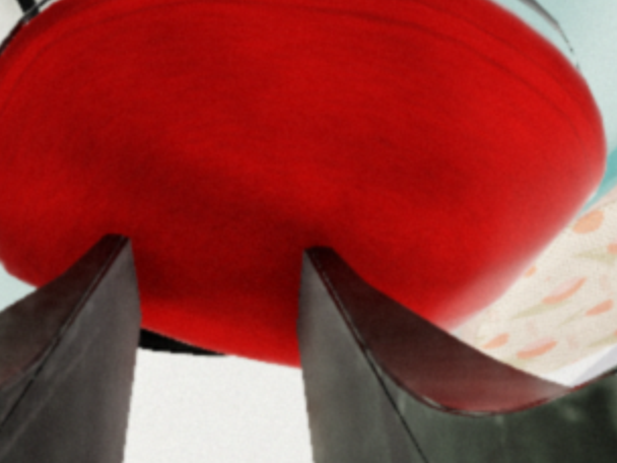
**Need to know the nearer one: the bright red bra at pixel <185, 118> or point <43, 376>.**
point <43, 376>

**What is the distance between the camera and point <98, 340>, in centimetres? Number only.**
10.3

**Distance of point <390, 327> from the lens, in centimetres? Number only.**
9.0

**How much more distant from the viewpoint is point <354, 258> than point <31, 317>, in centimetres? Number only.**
4.1

